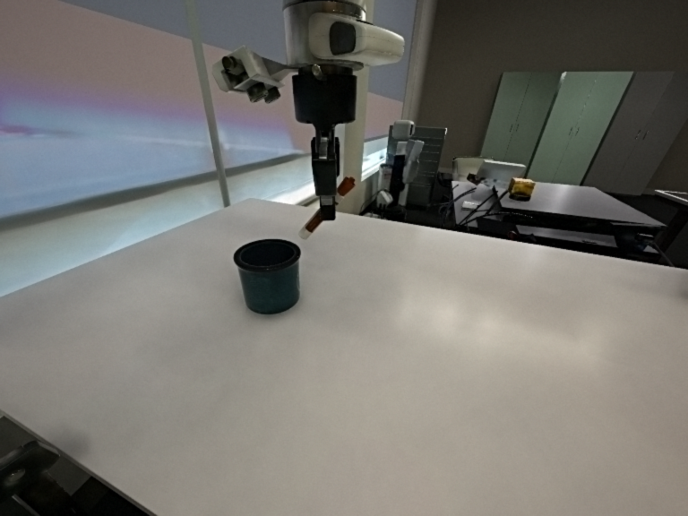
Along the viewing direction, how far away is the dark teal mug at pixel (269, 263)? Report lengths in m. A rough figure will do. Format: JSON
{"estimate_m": 0.47}

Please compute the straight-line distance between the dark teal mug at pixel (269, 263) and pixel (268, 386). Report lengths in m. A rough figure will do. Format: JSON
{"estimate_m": 0.22}

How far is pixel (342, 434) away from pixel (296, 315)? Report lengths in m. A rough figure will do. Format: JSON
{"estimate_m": 0.19}

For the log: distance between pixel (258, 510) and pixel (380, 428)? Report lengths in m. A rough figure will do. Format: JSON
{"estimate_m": 0.13}

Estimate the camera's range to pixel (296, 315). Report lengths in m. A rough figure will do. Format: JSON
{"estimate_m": 0.42}

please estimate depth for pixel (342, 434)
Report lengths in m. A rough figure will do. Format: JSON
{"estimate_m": 0.27}

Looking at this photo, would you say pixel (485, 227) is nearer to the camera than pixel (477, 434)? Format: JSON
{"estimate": false}

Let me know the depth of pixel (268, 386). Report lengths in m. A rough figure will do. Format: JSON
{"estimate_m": 0.31}

